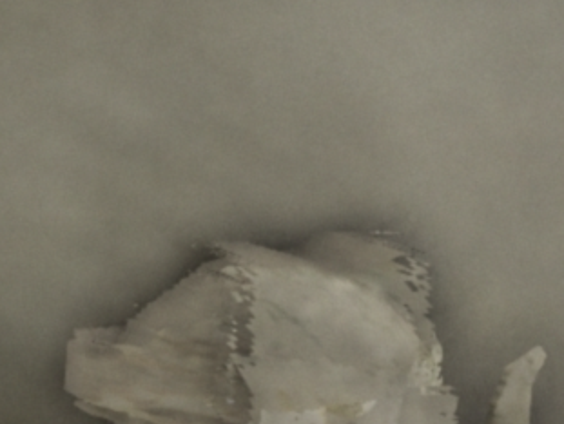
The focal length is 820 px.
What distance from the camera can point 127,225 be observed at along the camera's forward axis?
0.402 feet

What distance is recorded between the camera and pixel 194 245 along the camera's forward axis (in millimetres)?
123

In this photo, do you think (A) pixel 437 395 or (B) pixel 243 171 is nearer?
(A) pixel 437 395

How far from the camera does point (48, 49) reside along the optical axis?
0.12 metres

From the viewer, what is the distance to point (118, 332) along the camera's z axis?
0.13 m

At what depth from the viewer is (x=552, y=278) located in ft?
0.40

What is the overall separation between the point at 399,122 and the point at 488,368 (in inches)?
1.60

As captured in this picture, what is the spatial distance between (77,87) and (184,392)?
4.6cm

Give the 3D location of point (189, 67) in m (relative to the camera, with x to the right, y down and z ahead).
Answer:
(-0.013, -0.021, 0.117)

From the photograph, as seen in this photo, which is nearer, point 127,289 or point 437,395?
point 437,395

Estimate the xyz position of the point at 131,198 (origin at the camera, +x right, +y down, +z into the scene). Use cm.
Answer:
(-2.2, -0.2, 12.1)

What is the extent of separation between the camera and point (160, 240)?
123 millimetres

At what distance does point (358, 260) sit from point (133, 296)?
3.5cm

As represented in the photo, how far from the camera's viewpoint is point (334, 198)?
121 millimetres

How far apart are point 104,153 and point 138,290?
0.02 metres

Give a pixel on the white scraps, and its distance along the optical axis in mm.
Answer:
(204, 403), 114 mm

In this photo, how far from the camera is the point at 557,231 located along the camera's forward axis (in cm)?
12.1
